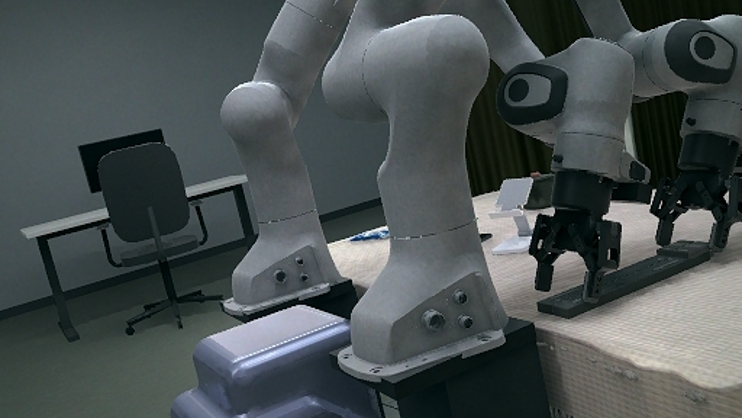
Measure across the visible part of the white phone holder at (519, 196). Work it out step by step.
Physical span ≈ 6.9 cm
Edges: (488, 216), (526, 216)
Span in the image = 526 - 488 = 38 px
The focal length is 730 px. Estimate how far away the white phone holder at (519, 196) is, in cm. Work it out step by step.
Depth = focal length × physical span / span in the image = 730 × 6.9 / 38 = 132.6 cm
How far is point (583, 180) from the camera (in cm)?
92.3
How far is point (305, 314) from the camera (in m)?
1.115
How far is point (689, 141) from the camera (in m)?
1.044
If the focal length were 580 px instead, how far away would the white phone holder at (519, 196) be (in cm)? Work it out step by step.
Depth = focal length × physical span / span in the image = 580 × 6.9 / 38 = 105.3 cm
